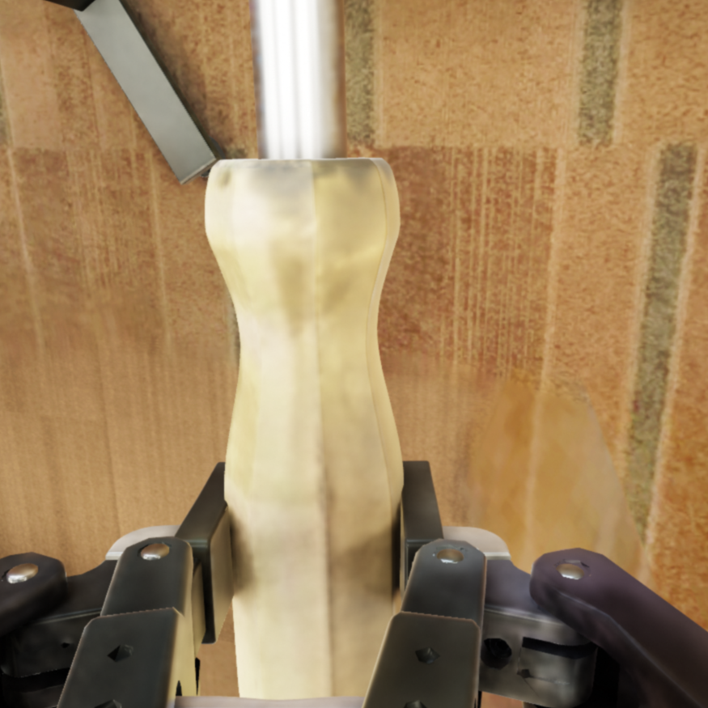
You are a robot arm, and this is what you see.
(1) For the surface at 655,493 and the surface at 52,527, whose distance to the camera is larger? Format: JSON
Solution: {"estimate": "surface at 52,527"}
(2) For the surface at 594,220 and the surface at 400,523, whose distance to the camera is larger? Format: JSON
Solution: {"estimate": "surface at 594,220"}
(3) Could you check if the surface at 129,65 is closer to the camera than 70 centimeters? Format: JSON
Solution: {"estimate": false}
(4) Say whether the surface at 195,212 is located less than 200 centimeters from the camera that shot this. Format: JSON
Solution: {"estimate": true}
(5) How distant is the surface at 129,65 from the surface at 655,493, in centimeters? Format: JSON
Solution: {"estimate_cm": 95.7}
